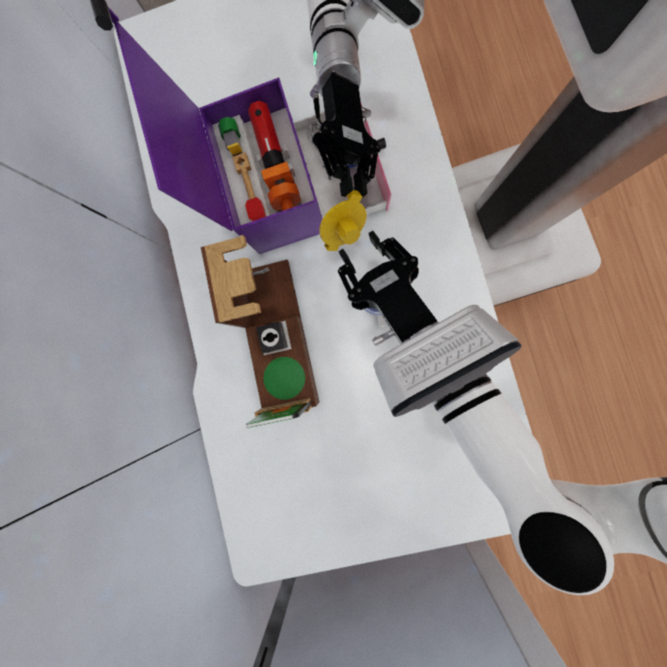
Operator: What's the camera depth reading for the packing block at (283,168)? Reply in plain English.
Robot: The distance from the camera to the packing block at (283,168) is 46.9 cm.
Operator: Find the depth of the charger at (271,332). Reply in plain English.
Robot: As far as I can tell, the charger at (271,332) is 50.7 cm from the camera.
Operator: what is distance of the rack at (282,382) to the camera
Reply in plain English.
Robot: The depth of the rack at (282,382) is 52.7 cm.
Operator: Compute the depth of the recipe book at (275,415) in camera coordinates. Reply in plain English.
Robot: The photo places the recipe book at (275,415) at a depth of 44.0 cm.
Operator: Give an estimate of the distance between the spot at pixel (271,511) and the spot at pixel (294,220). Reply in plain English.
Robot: The distance of the spot at pixel (271,511) from the spot at pixel (294,220) is about 53.3 cm.
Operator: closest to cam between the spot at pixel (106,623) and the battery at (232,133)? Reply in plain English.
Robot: Comparing the spot at pixel (106,623) with the battery at (232,133), the nearer to the camera is the spot at pixel (106,623).
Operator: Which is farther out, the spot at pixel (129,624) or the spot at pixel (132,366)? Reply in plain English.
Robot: Comparing how far the spot at pixel (129,624) and the spot at pixel (132,366) are from the camera, the farther is the spot at pixel (132,366).
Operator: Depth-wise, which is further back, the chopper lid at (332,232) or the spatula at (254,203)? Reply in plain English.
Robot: Of the chopper lid at (332,232) and the spatula at (254,203), the more remote from the camera is the spatula.
